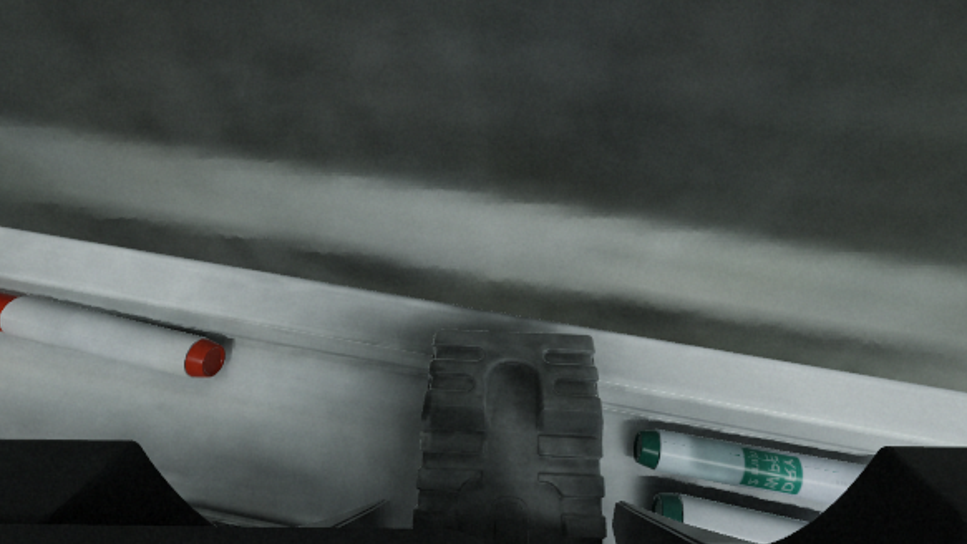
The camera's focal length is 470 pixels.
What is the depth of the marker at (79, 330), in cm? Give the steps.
True size ~ 9.6 cm
Endpoints: (1, 312), (223, 363)
Apparent size = sqrt((223 - 1)**2 + (363 - 312)**2) = 228 px
Depth = focal length * true size / apparent size = 470 * 9.6 / 228 = 19.8 cm
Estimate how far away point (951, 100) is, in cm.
36.2
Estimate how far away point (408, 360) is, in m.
0.206
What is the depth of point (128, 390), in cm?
20.6
